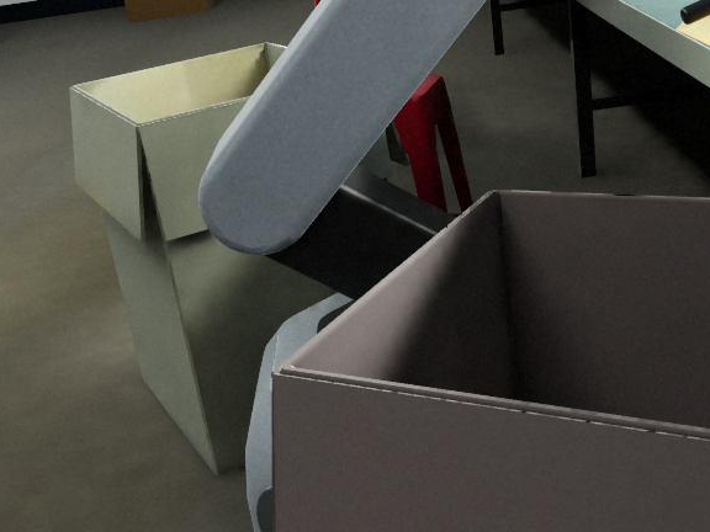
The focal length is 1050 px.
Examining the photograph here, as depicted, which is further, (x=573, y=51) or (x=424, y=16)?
(x=573, y=51)

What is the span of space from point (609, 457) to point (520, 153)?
101.99 inches

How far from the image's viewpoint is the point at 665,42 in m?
0.851

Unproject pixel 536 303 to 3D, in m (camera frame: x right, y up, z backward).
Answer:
(0.175, -0.036, -1.012)

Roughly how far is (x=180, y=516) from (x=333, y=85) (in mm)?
760

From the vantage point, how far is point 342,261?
1297 mm

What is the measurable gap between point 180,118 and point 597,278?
751 mm

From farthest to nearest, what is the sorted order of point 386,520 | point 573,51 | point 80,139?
1. point 573,51
2. point 80,139
3. point 386,520

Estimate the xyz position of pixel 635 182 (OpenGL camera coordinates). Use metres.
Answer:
(0.731, 0.217, -2.731)

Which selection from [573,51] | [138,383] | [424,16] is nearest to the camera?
[424,16]

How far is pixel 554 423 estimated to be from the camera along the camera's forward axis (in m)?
0.606

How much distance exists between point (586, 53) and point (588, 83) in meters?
0.078

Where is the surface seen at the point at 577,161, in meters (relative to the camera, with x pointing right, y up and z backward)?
(0.629, 0.295, -2.965)

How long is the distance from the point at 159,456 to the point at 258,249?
25.76 inches

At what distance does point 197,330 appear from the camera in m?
1.615

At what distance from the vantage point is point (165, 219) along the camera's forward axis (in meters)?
1.526

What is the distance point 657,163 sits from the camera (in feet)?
9.365

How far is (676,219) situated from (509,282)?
0.178 meters

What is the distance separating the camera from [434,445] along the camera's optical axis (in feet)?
2.129

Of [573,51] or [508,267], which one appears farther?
[573,51]

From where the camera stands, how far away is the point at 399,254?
50.93 inches

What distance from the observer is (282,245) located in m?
1.270

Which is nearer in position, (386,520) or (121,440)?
(386,520)
